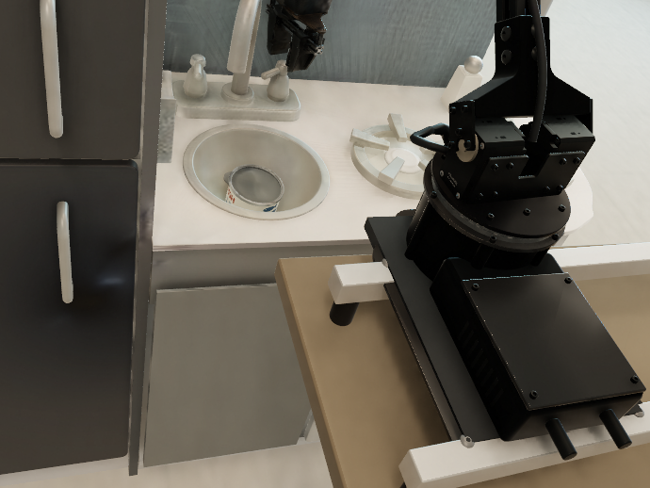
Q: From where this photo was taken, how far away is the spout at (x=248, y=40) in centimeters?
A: around 64.7 centimeters
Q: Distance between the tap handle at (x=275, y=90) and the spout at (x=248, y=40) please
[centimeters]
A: around 14.4 centimeters
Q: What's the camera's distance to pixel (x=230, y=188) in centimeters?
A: around 73.1 centimeters
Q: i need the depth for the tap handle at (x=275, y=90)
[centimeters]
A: around 78.8 centimeters
